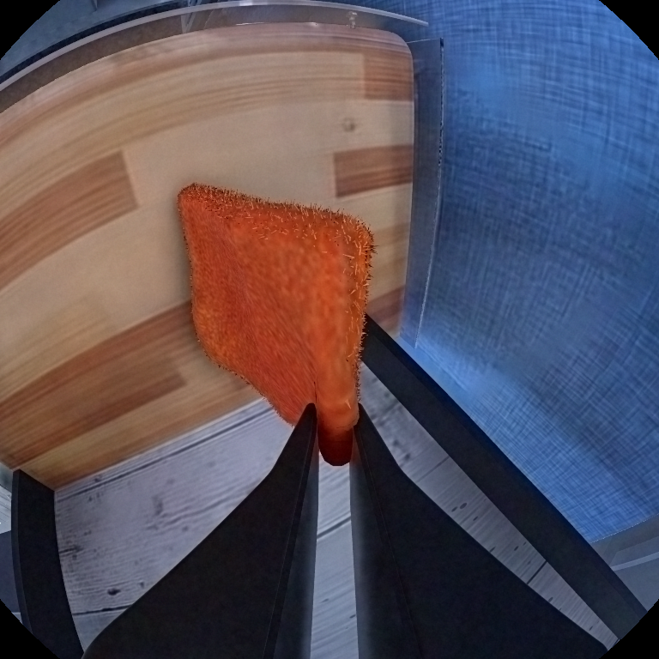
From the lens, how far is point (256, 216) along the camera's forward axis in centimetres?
7.0

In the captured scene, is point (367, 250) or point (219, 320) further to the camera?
point (219, 320)

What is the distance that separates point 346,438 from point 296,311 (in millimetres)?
31

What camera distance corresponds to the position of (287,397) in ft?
0.337

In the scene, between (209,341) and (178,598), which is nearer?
(178,598)

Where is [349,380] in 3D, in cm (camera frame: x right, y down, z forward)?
(0.4, 1.1, 6.3)

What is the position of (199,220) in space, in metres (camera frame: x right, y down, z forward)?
(-0.053, -0.045, 0.106)

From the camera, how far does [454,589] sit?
0.023m

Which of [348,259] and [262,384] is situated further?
[262,384]

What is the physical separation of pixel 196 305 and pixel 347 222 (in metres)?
0.107

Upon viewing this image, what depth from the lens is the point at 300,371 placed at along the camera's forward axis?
79 mm

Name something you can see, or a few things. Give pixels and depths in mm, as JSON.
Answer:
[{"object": "folded orange towel", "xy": [268, 307], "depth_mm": 81}]

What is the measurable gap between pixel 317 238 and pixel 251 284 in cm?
3.0

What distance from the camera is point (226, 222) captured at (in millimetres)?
78

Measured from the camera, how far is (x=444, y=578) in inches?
0.96

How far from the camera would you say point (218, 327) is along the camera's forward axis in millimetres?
138

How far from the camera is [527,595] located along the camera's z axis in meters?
0.019

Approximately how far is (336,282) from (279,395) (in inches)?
2.74
